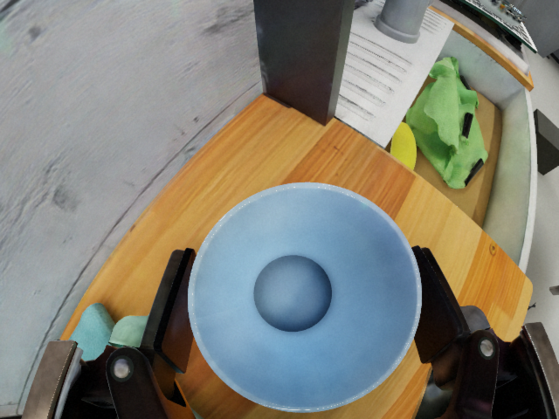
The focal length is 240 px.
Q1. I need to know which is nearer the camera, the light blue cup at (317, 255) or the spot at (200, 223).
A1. The light blue cup at (317, 255)

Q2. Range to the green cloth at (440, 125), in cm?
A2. About 19.6cm

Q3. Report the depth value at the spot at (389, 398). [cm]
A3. About 8.8cm

